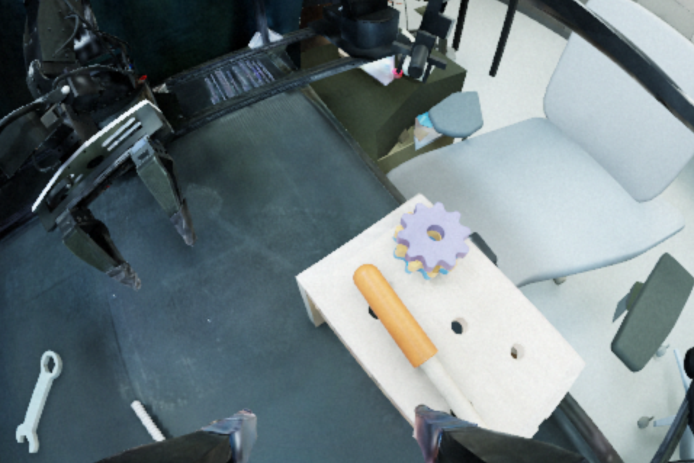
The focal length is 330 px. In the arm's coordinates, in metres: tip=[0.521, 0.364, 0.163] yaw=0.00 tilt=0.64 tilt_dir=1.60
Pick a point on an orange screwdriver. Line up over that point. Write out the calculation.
Orange screwdriver: pixel (407, 325)
Going straight down, the gripper lands at: (338, 407)
Offset right in the image ≈ 0.044 m
Offset up in the image ≈ 0.053 m
Image right, in the arm's axes = (cos(yaw), sin(yaw)) = (cos(0.00), sin(0.00)) = (1.000, 0.000)
Image up, in the arm's axes = (-sin(yaw), cos(yaw)) = (0.000, 1.000)
Move = offset right × image right + offset up × image up = 0.044 × (1.000, 0.000) + 0.053 × (0.000, 1.000) = (0.044, 0.053) m
New position = tip + move = (0.521, 0.364) + (0.044, 0.053) = (0.565, 0.417) m
Length of the move = √(0.044² + 0.053²) = 0.069 m
Lined up already (within 0.02 m)? 0.069 ≥ 0.02, so no
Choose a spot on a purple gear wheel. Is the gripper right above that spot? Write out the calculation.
Purple gear wheel: pixel (440, 257)
Going straight down, the gripper lands at: (338, 407)
Offset right in the image ≈ 0.070 m
Offset up in the image ≈ 0.097 m
Image right, in the arm's axes = (cos(yaw), sin(yaw)) = (cos(0.00), sin(0.00)) = (1.000, 0.000)
Image up, in the arm's axes = (-sin(yaw), cos(yaw)) = (0.000, 1.000)
Move = offset right × image right + offset up × image up = 0.070 × (1.000, 0.000) + 0.097 × (0.000, 1.000) = (0.070, 0.097) m
New position = tip + move = (0.521, 0.364) + (0.070, 0.097) = (0.591, 0.461) m
Length of the move = √(0.070² + 0.097²) = 0.120 m
Lined up (within 0.02 m)? 0.120 ≥ 0.02, so no
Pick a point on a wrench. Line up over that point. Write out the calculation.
Wrench: pixel (42, 382)
Going straight down, the gripper lands at: (338, 407)
Offset right in the image ≈ -0.384 m
Offset up in the image ≈ -0.043 m, ignoring height (the point only appears above the landing spot because of the viewpoint)
Image right, in the arm's axes = (cos(yaw), sin(yaw)) = (cos(0.00), sin(0.00)) = (1.000, 0.000)
Image up, in the arm's axes = (-sin(yaw), cos(yaw)) = (0.000, 1.000)
Move = offset right × image right + offset up × image up = -0.384 × (1.000, 0.000) + (-0.043) × (0.000, 1.000) = (-0.384, -0.043) m
New position = tip + move = (0.521, 0.364) + (-0.384, -0.043) = (0.137, 0.321) m
Length of the move = √((-0.384)² + (-0.043)²) = 0.386 m
Lined up already (within 0.02 m)? 0.386 ≥ 0.02, so no
